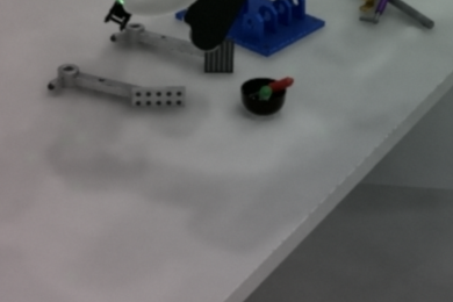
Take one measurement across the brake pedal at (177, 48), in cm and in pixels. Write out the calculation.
True size ≈ 15.3 cm
Edge pixels: (110, 38), (233, 57)
Apparent size = √((233 − 110)² + (57 − 38)²) = 124 px
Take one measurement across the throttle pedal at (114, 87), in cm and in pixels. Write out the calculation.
True size ≈ 14.8 cm
Edge pixels: (57, 76), (185, 102)
Apparent size = √((185 − 57)² + (102 − 76)²) = 131 px
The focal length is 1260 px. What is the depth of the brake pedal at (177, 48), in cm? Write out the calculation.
Distance = focal length × true size / apparent size = 1260 × 15.3 / 124 = 155.5 cm
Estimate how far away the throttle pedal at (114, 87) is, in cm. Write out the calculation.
Distance = focal length × true size / apparent size = 1260 × 14.8 / 131 = 142.4 cm
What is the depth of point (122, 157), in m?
1.296
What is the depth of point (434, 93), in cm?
148.3
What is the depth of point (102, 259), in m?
1.145
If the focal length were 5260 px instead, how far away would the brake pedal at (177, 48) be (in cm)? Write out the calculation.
Distance = focal length × true size / apparent size = 5260 × 15.3 / 124 = 649.0 cm
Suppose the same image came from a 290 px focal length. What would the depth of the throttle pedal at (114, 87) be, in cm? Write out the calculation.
Distance = focal length × true size / apparent size = 290 × 14.8 / 131 = 32.8 cm
